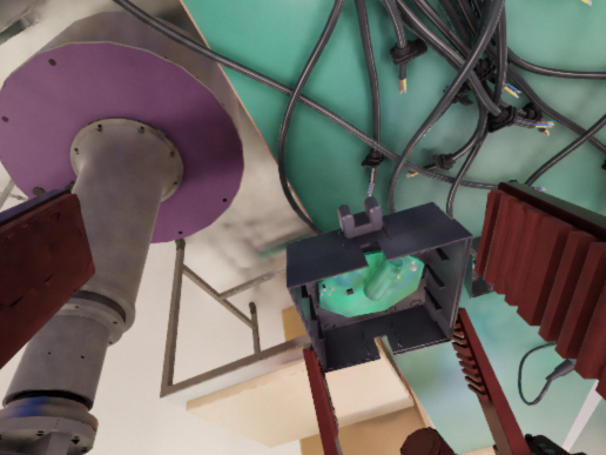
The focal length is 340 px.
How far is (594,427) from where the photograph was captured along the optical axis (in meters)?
1.307

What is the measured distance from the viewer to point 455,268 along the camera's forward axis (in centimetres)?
15.5

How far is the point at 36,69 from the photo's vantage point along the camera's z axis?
0.613 meters

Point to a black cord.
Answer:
[450, 158]

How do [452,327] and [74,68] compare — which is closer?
[452,327]

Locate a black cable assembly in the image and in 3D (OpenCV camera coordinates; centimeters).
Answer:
(472, 24), at (11.3, -13.7, 23.5)

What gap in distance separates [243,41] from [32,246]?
202 millimetres

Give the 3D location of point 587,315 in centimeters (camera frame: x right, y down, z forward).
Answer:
(4.3, 1.3, 5.7)

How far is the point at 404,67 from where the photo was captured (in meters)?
0.241

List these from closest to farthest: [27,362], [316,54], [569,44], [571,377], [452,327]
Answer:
1. [452,327]
2. [316,54]
3. [569,44]
4. [27,362]
5. [571,377]

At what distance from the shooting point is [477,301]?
1.712 feet

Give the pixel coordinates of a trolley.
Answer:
[176,397]

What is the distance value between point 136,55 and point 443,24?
0.624m

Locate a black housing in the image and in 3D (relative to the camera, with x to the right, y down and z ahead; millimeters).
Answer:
(405,254), at (38, 10, 134)

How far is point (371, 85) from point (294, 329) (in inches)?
66.48

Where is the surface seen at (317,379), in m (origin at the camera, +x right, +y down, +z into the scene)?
(0.007, 0.079, 0.183)

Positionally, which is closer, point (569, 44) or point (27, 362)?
point (569, 44)

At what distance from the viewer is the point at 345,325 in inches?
8.33

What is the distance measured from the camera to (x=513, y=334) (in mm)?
627

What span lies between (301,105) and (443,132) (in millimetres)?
129

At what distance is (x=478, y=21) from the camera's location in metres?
0.241
